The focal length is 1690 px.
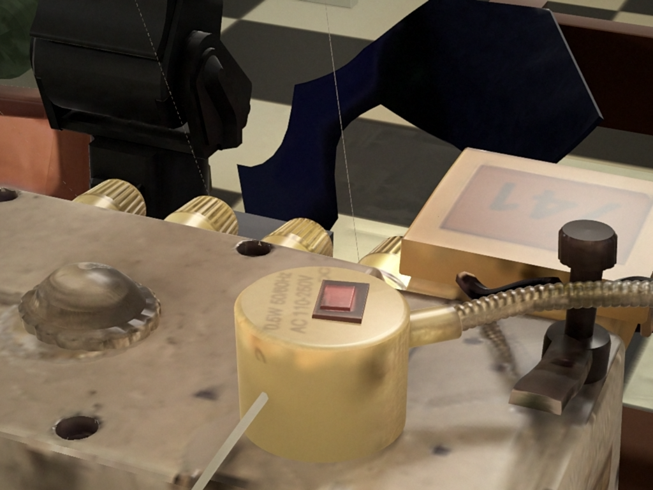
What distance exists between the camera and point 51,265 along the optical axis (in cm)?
41.4

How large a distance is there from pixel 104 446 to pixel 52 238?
9.5 centimetres

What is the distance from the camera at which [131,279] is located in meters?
0.392

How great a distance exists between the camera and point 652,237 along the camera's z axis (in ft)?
1.329

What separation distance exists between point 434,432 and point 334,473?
25 millimetres

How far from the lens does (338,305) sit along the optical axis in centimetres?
33.5

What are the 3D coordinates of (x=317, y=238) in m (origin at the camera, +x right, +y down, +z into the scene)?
(-0.002, -0.002, 0.474)

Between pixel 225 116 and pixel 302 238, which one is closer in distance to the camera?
pixel 302 238

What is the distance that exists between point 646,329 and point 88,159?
2.943 feet

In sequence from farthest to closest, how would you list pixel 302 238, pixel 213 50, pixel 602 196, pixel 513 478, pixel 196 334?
1. pixel 213 50
2. pixel 302 238
3. pixel 602 196
4. pixel 196 334
5. pixel 513 478

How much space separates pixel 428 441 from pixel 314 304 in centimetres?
3.8

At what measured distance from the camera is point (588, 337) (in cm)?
36.7

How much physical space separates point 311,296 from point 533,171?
0.110 meters

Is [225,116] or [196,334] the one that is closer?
[196,334]

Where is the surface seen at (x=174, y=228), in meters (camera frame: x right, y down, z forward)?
(-0.039, -0.004, 0.432)

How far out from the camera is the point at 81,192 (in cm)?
126.4

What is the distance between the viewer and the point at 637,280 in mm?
355

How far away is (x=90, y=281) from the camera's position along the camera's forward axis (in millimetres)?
382

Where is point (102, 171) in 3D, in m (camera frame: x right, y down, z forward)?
(-0.106, -0.035, 0.803)

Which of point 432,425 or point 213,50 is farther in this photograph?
point 213,50

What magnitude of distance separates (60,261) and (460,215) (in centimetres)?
9.9

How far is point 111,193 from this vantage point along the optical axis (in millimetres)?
494

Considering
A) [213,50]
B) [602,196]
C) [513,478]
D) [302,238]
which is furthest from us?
[213,50]
